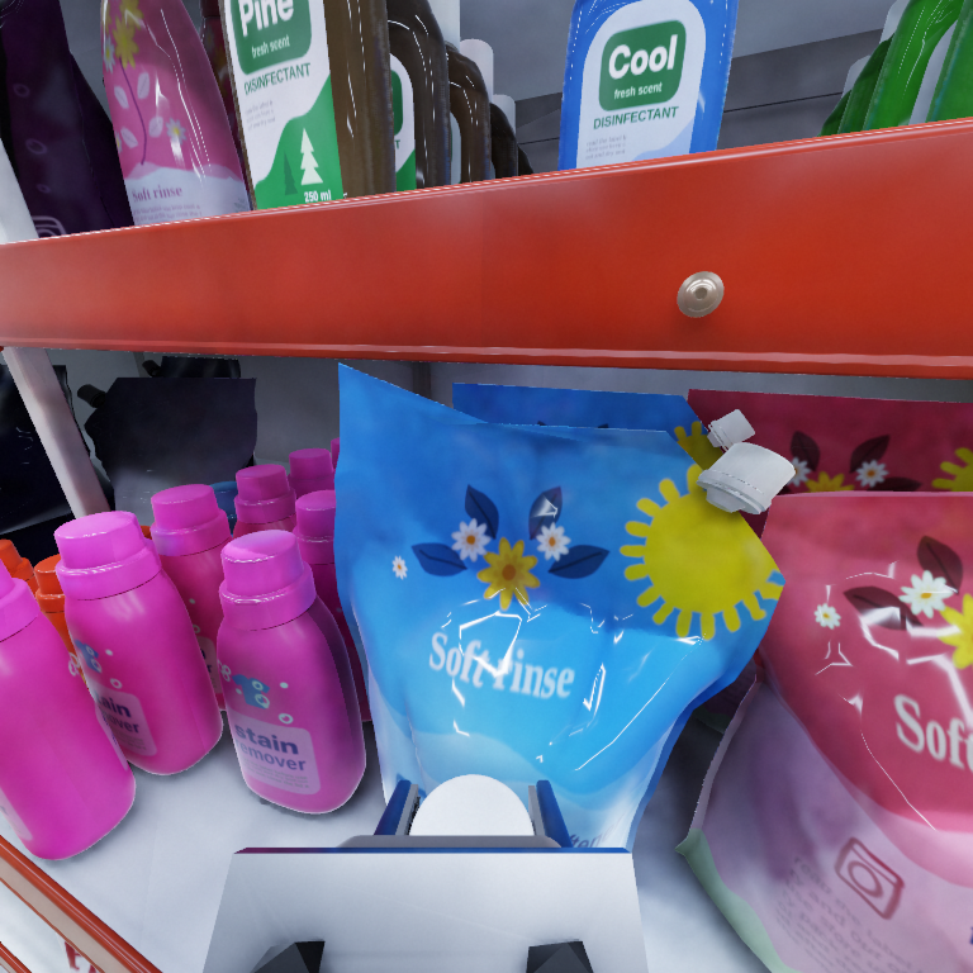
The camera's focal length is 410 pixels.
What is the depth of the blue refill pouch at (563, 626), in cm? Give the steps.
Real span: about 17.4 cm
Edge pixels: (337, 582), (748, 662)
Apparent span = sqrt((748 - 337)^2 + (662 - 582)^2) = 419 px
Depth = focal length * real span / apparent span = 410 * 17.4 / 419 = 17.0 cm
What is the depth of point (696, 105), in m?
0.179
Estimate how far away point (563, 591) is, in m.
0.165
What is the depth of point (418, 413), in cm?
15.4
